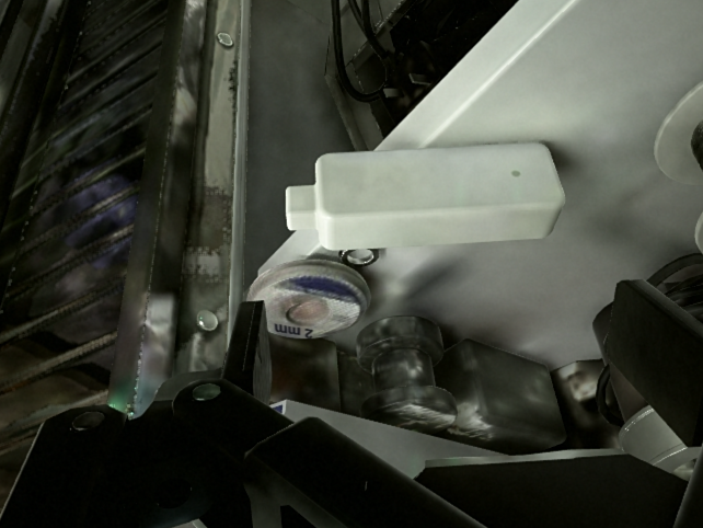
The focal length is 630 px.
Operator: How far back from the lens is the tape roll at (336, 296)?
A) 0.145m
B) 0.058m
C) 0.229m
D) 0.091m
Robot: C) 0.229m
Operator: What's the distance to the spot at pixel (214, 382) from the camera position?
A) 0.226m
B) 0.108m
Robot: B) 0.108m
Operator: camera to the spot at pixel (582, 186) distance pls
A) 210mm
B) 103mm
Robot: A) 210mm
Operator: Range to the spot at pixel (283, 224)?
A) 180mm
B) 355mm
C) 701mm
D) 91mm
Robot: B) 355mm
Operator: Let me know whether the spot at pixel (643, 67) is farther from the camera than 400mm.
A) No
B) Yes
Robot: A) No
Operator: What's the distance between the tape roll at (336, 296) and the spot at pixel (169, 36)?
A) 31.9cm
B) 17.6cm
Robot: B) 17.6cm
